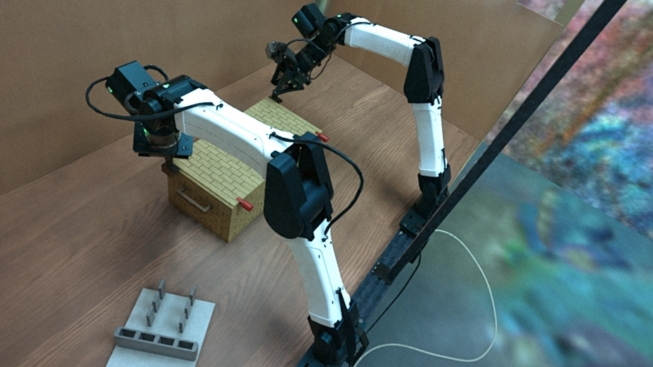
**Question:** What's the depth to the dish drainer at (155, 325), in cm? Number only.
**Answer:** 76.6

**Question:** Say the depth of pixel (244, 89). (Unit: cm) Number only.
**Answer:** 133.4

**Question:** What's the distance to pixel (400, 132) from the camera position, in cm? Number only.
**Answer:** 139.6

